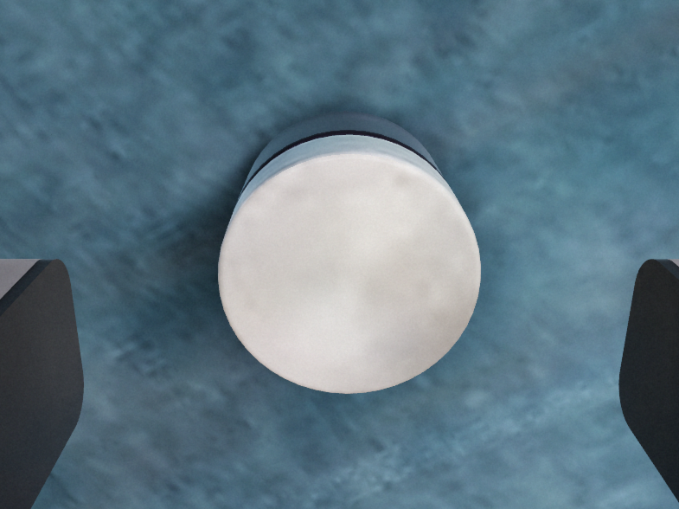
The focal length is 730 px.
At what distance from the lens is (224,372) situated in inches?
6.18

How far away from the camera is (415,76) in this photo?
135mm

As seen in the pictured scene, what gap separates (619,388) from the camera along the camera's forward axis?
0.307ft

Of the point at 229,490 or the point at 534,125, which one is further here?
the point at 229,490

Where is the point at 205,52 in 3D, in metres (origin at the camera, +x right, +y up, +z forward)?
(-0.024, 0.037, 0.132)

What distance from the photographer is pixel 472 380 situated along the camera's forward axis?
0.159m

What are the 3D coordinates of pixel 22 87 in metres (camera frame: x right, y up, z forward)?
(-0.059, 0.031, 0.134)

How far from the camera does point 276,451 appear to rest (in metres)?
0.165

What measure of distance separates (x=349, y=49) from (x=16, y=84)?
2.43 inches

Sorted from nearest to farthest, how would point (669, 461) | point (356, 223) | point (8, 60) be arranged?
point (669, 461) < point (356, 223) < point (8, 60)

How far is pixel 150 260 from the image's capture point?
0.147 meters

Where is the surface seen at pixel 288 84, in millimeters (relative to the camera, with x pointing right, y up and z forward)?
(-9, 31, 135)

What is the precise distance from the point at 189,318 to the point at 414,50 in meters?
0.070

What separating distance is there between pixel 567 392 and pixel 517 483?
2.6cm

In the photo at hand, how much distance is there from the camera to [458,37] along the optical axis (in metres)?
0.132

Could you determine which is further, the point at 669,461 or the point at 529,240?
the point at 529,240

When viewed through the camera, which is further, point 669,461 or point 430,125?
point 430,125

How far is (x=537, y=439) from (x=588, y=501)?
22 mm

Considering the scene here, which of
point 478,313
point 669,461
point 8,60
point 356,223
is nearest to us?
point 669,461

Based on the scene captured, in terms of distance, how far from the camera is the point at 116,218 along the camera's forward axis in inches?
5.66

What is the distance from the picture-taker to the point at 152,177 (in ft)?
0.462

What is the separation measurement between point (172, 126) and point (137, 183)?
0.013 meters

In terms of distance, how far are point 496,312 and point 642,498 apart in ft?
0.199
